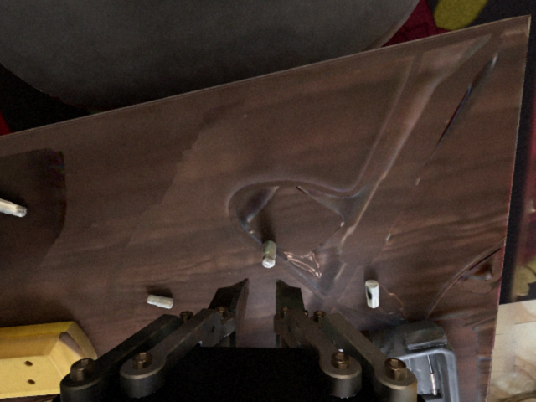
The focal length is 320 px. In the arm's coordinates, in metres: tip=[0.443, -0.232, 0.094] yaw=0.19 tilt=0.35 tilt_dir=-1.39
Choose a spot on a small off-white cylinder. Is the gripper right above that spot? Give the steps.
Small off-white cylinder: at (270, 253)
Going straight down, the gripper lands at: (265, 239)
Error right in the image ≈ 0.005 m
Error up in the image ≈ -0.001 m
Image right, in the arm's axes = (cos(yaw), sin(yaw)) = (cos(0.19), sin(0.19)) = (0.982, 0.189)
Image up, in the arm's axes = (-sin(yaw), cos(yaw)) = (-0.189, 0.982)
Move = error right × image right + error up × image up = 0.005 × (0.982, 0.189) + (-0.001) × (-0.189, 0.982) = (0.005, 0.000) m
New position = tip + move = (0.443, -0.232) + (0.005, 0.000) = (0.448, -0.232) m
Distance to move = √(0.005² + 0.000²) = 0.005 m
Lined up (within 0.02 m)? 0.005 < 0.02, so yes
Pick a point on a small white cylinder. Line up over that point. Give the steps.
Small white cylinder: at (1, 203)
Going straight down, the gripper lands at: (265, 239)
Error right in the image ≈ -0.182 m
Error up in the image ≈ 0.033 m
Image right, in the arm's axes = (cos(yaw), sin(yaw)) = (cos(0.19), sin(0.19)) = (0.982, 0.189)
Image up, in the arm's axes = (-sin(yaw), cos(yaw)) = (-0.189, 0.982)
Move = error right × image right + error up × image up = -0.182 × (0.982, 0.189) + 0.033 × (-0.189, 0.982) = (-0.185, -0.002) m
New position = tip + move = (0.443, -0.232) + (-0.185, -0.002) = (0.258, -0.234) m
Distance to move = √((-0.185)² + (-0.002)²) = 0.185 m
Lined up already (within 0.02 m)? 0.185 ≥ 0.02, so no
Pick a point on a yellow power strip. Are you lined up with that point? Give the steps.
Yellow power strip: at (71, 343)
Going straight down, the gripper lands at: (265, 239)
Error right in the image ≈ -0.162 m
Error up in the image ≈ -0.092 m
Image right, in the arm's axes = (cos(yaw), sin(yaw)) = (cos(0.19), sin(0.19)) = (0.982, 0.189)
Image up, in the arm's axes = (-sin(yaw), cos(yaw)) = (-0.189, 0.982)
Move = error right × image right + error up × image up = -0.162 × (0.982, 0.189) + (-0.092) × (-0.189, 0.982) = (-0.142, -0.121) m
New position = tip + move = (0.443, -0.232) + (-0.142, -0.121) = (0.301, -0.353) m
Distance to move = √((-0.142)² + (-0.121)²) = 0.187 m
Lined up (within 0.02 m)? 0.187 ≥ 0.02, so no
